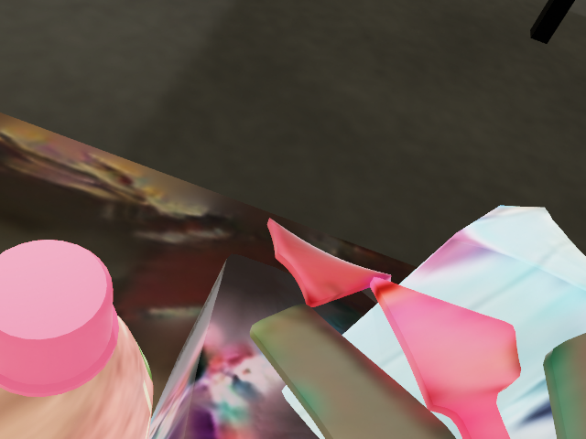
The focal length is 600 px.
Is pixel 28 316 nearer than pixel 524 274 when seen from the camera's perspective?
Yes

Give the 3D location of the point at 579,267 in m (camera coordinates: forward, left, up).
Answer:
(0.234, -0.112, -0.019)

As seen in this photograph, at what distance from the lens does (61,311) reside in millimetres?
142

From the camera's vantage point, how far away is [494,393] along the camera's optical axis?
0.688ft

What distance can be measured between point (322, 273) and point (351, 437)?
3.80 inches

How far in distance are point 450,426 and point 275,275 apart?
0.483 ft

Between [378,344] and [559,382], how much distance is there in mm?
84

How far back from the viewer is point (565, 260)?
0.237m

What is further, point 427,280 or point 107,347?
point 427,280

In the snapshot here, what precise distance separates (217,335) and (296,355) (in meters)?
0.076

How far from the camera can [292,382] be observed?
22.8cm

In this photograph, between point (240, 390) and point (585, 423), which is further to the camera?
point (240, 390)

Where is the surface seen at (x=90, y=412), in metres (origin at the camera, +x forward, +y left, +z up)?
(0.162, 0.055, -0.052)

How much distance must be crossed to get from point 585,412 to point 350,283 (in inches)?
4.63

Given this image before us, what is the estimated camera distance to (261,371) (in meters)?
0.301

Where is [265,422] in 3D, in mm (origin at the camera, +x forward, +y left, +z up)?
(279, 13, -94)

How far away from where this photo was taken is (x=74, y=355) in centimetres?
14.5

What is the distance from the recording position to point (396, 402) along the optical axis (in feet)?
0.711

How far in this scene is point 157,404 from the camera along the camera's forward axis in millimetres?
352

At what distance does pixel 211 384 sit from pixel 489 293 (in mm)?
133

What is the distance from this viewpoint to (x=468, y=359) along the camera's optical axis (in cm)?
22.4

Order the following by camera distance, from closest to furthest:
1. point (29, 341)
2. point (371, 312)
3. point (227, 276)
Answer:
point (29, 341), point (371, 312), point (227, 276)

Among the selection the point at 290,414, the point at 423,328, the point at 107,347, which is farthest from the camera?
the point at 290,414
